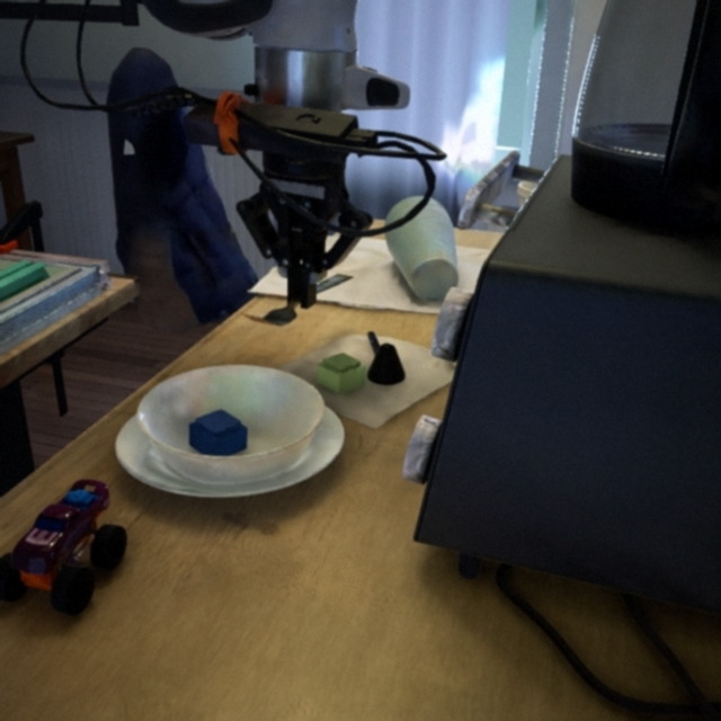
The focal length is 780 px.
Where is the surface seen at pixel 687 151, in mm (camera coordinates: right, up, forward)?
(174, 111, 417)

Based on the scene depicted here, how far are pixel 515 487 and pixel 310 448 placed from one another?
200 millimetres

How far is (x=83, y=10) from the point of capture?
74.9cm

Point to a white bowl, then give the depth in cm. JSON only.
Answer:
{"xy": [252, 394], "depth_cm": 64.3}

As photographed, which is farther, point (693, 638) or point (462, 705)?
point (693, 638)

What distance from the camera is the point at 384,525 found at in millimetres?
538

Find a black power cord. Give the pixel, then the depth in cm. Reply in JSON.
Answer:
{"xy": [625, 701], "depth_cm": 39.9}

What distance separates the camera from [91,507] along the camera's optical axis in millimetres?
475

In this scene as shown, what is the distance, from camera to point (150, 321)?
4.234ft

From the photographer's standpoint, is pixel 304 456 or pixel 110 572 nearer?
pixel 110 572

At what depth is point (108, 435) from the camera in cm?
63.5

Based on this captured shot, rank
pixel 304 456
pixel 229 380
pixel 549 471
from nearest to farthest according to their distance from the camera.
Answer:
pixel 549 471
pixel 304 456
pixel 229 380

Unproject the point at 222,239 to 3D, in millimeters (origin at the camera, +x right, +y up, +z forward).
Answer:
(-211, 185, 1196)

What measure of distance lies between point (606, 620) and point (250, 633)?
0.208 meters

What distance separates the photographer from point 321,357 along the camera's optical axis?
2.557 feet

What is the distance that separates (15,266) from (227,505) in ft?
2.079

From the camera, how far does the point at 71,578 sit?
44.0 cm

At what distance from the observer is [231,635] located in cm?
44.1

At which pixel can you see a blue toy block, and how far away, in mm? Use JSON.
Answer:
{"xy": [204, 430], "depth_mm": 592}

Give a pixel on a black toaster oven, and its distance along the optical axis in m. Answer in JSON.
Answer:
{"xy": [568, 353], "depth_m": 0.404}

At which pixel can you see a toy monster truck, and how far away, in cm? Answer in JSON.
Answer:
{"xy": [69, 595], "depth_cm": 43.8}

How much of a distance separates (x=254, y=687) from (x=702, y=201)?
0.365m
